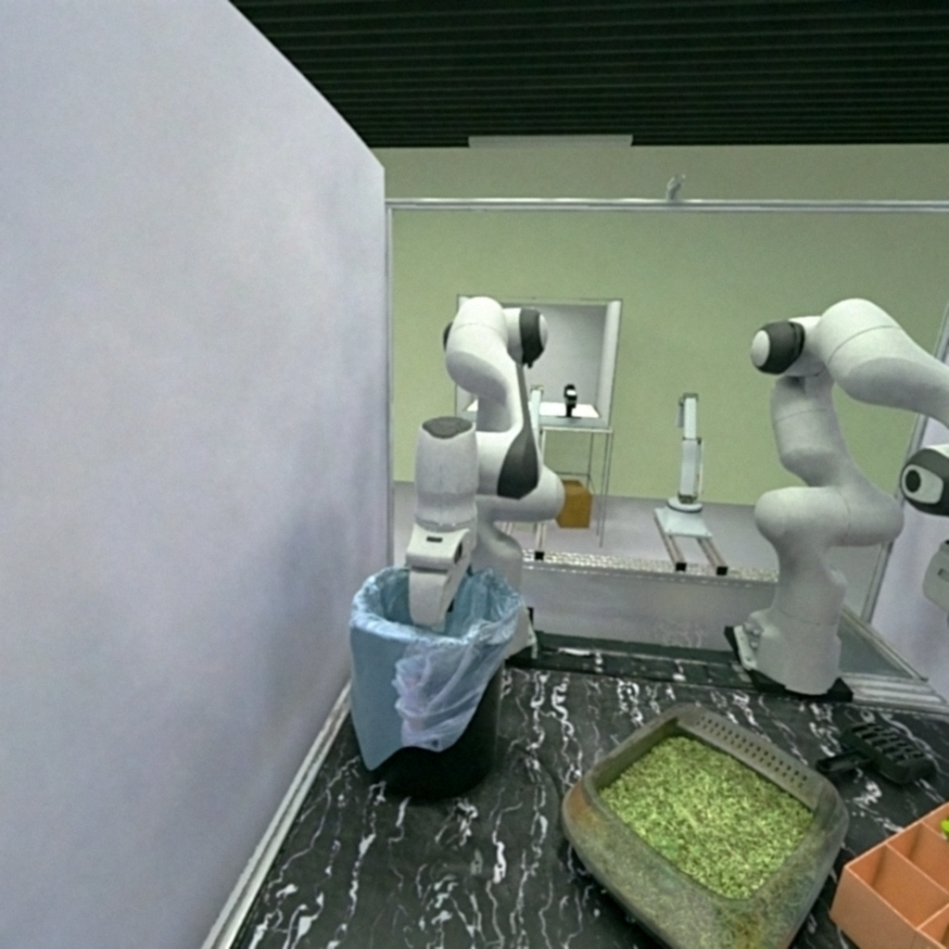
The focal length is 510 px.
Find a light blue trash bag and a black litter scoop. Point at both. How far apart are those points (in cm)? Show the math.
Light blue trash bag: at (417, 701), depth ≈ 68.1 cm
Black litter scoop: at (899, 775), depth ≈ 79.3 cm
Difference across the image ≈ 75.0 cm
Depth difference = 79.3 - 68.1 = 11.2 cm
Straight-line distance = √(difference across the image² + depth difference²) = √(75.0² + 11.2²) = 75.8 cm
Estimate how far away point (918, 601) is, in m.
1.113
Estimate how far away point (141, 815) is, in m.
0.511
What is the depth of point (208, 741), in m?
0.616
